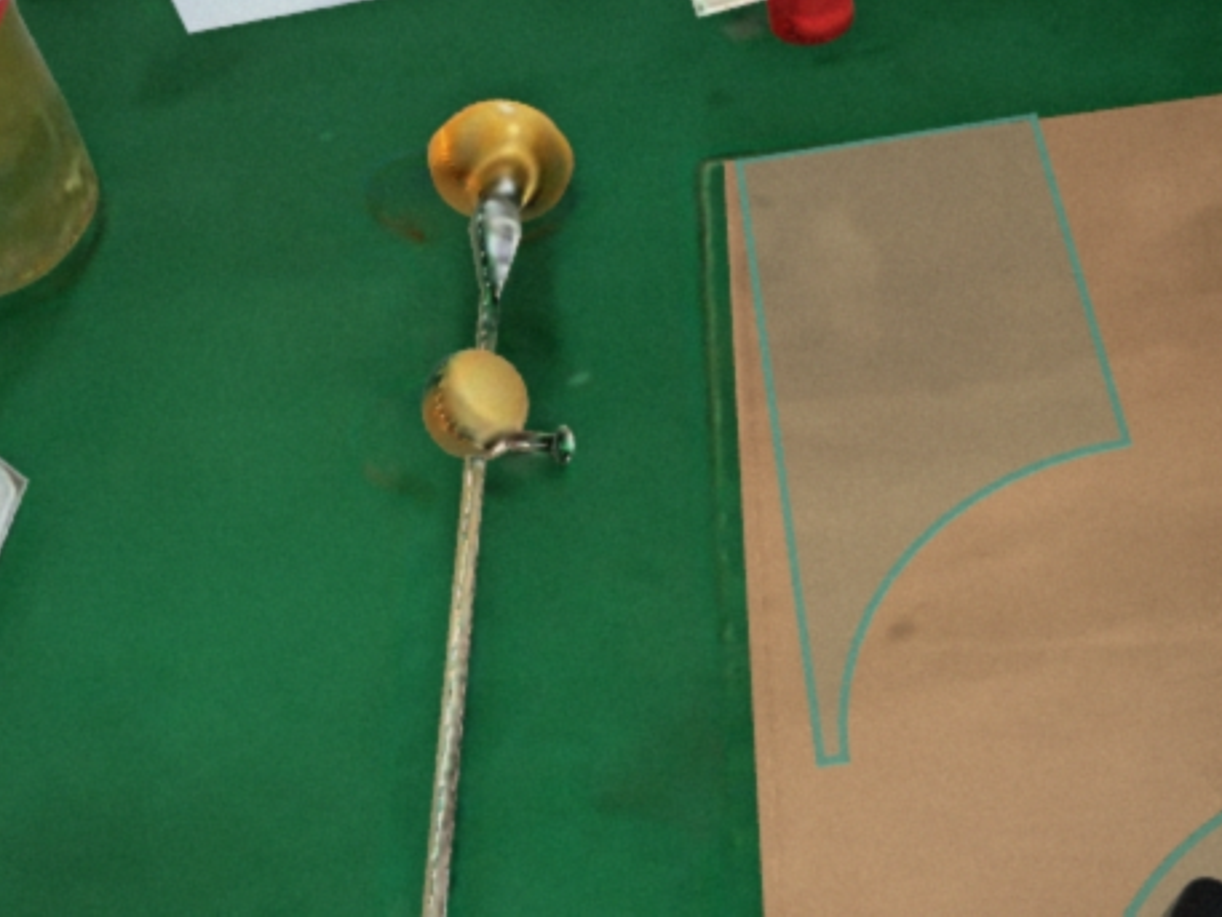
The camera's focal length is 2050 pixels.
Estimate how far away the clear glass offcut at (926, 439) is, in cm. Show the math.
True span ≈ 9.9 cm
Edge pixels: (775, 460), (1123, 413)
Apparent span = √((1123 − 775)² + (460 − 413)²) = 351 px
Depth = focal length × true span ÷ apparent span = 2050 × 9.9 ÷ 351 = 57.8 cm
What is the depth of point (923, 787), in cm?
52.0
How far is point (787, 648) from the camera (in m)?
0.555
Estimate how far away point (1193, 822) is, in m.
0.500
